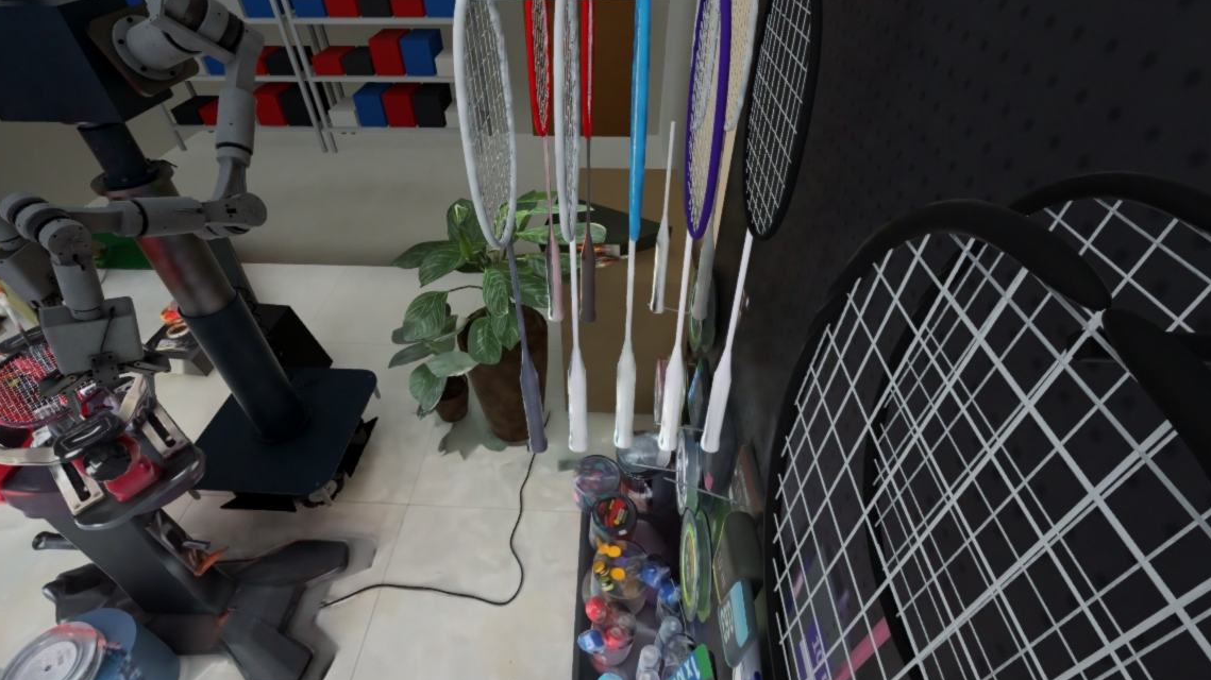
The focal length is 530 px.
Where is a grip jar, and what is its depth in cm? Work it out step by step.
Pixel: (609, 632)
Edge pixels: (599, 661), (616, 601)
Size in pixels = √((616 - 599)² + (661 - 601)²) = 62 px
Physical size ≈ 16.5 cm
Depth = focal length × physical size / size in pixels = 530 × 16.5 / 62 = 141.0 cm
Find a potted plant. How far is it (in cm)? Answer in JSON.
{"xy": [501, 366], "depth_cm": 175.7}
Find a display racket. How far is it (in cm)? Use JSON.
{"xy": [641, 86], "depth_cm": 42.3}
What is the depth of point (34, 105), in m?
1.082
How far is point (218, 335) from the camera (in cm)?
150.7
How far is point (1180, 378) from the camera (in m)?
0.079
